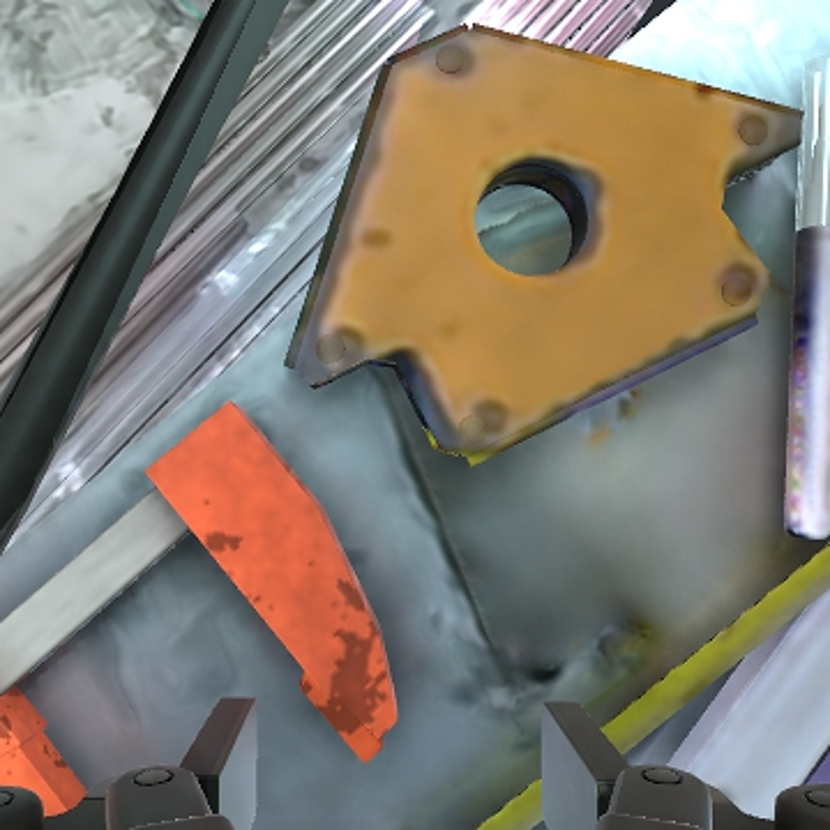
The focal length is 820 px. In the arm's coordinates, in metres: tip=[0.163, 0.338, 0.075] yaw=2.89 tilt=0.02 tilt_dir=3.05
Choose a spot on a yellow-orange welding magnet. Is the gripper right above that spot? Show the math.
Yellow-orange welding magnet: pixel (453, 326)
Where the gripper would land: (388, 683)
Gap right in the picture ~ 0.016 m
Gap up in the picture ~ 0.088 m
Picture right, in the arm's axes = (cos(yaw), sin(yaw)) = (cos(2.89), sin(2.89)) = (-0.969, 0.249)
Picture up, in the arm's axes = (-sin(yaw), cos(yaw)) = (-0.249, -0.969)
Move = gap right * picture right + gap up * picture up = 0.016 * (-0.969, 0.249) + 0.088 * (-0.249, -0.969) = (-0.037, -0.081) m
Target = tip + move = (0.163, 0.338) + (-0.037, -0.081) = (0.126, 0.257) m
Length of the move = sqrt((-0.037)**2 + (-0.081)**2) = 0.089 m
Lined up (within 0.02 m)? 0.089 >= 0.02, so no
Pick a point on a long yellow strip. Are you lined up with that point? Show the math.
Long yellow strip: pixel (778, 612)
Where the gripper would land: (388, 683)
Gap right in the picture ~ 0.099 m
Gap up in the picture ~ 0.015 m
Picture right, in the arm's axes = (cos(yaw), sin(yaw)) = (cos(2.89), sin(2.89)) = (-0.969, 0.249)
Picture up, in the arm's axes = (-sin(yaw), cos(yaw)) = (-0.249, -0.969)
Move = gap right * picture right + gap up * picture up = 0.099 * (-0.969, 0.249) + 0.015 * (-0.249, -0.969) = (-0.100, 0.010) m
Target = tip + move = (0.163, 0.338) + (-0.100, 0.010) = (0.063, 0.348) m
Length of the move = sqrt((-0.100)**2 + 0.010**2) = 0.100 m
Lined up (within 0.02 m)? 0.100 >= 0.02, so no
